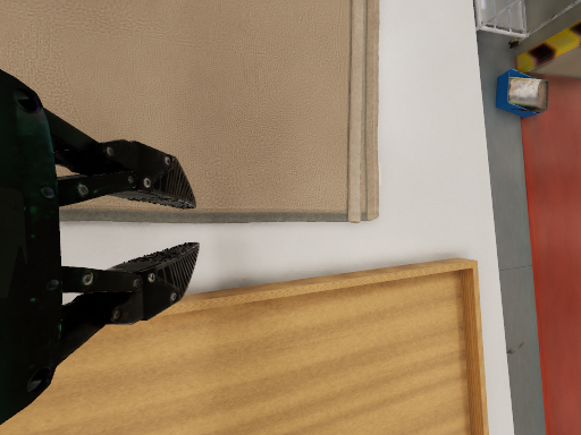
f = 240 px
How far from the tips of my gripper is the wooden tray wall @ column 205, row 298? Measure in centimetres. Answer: 6.8 centimeters
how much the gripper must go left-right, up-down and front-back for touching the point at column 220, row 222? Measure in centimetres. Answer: 0.9 centimeters to the right, 0.2 centimeters up and 4.0 centimeters forward
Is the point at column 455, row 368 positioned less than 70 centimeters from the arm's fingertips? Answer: yes
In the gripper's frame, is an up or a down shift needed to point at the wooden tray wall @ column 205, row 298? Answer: down
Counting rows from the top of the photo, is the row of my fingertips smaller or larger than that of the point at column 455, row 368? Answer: smaller
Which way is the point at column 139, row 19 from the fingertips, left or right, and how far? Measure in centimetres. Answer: 6.0 centimeters to the left
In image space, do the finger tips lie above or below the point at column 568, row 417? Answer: above
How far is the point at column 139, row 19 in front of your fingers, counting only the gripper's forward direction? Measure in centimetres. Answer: 1.9 centimeters
